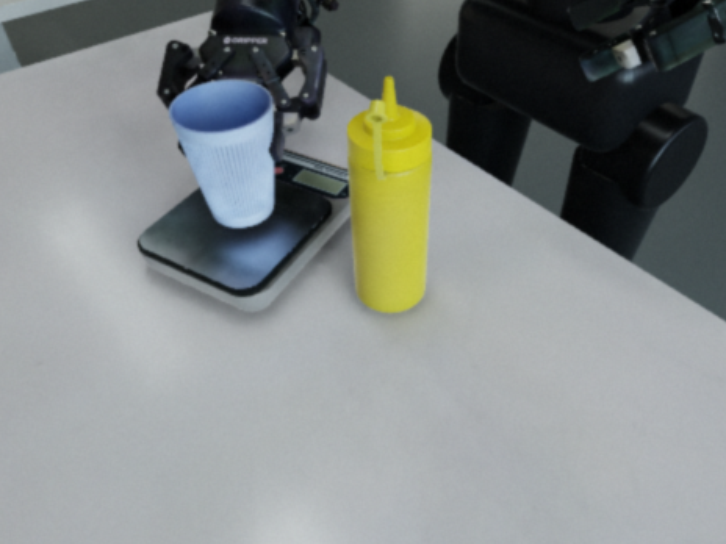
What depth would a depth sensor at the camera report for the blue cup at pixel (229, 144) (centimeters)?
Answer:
48.0
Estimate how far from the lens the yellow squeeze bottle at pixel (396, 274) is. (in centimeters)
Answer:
50.6
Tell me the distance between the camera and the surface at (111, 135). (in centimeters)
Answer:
76.6
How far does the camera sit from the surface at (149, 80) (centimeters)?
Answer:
86.5
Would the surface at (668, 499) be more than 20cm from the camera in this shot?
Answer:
Yes
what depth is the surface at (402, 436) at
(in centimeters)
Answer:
45.6
